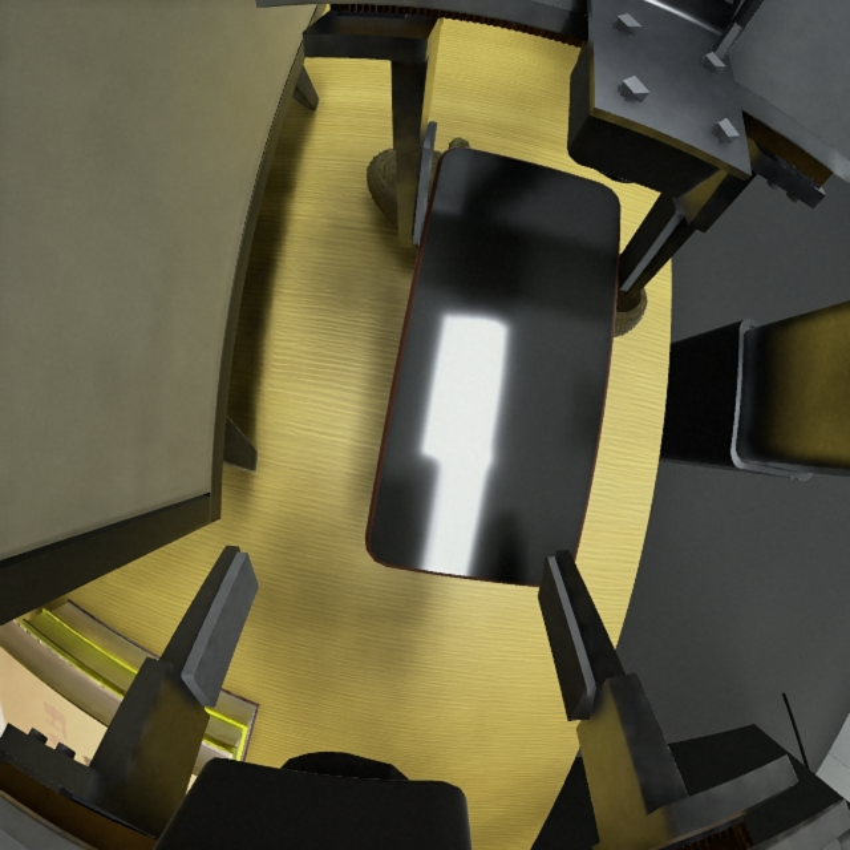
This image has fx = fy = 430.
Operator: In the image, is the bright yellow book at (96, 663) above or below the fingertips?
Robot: Below
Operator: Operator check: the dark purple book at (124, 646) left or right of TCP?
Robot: Left
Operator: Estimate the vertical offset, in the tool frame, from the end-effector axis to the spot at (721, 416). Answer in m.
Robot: Down 0.072m
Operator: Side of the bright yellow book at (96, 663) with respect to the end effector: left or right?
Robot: Left
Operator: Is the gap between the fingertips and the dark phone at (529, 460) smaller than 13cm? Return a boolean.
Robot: True
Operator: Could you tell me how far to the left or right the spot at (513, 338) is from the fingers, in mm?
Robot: Right 38mm
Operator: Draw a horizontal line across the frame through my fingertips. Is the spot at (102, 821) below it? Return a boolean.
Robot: True
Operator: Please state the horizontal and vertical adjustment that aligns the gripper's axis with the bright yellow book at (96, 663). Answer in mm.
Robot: Left 299mm and down 235mm
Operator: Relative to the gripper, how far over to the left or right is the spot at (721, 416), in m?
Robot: Right 0.322m
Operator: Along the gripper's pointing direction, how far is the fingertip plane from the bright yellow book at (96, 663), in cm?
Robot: 6.9cm
